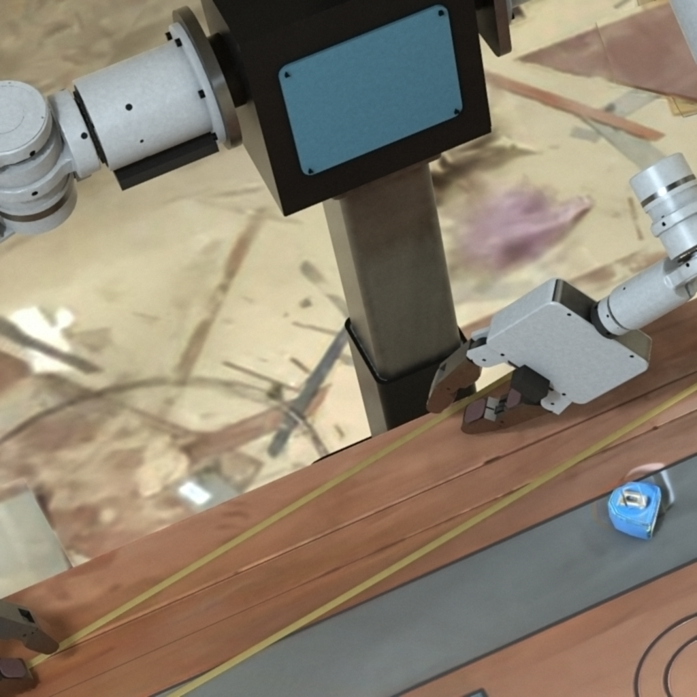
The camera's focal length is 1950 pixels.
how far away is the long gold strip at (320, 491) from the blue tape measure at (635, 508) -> ~0.40 m
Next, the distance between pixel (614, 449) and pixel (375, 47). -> Looks like 0.58 m.
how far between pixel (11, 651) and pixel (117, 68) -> approx 0.71 m
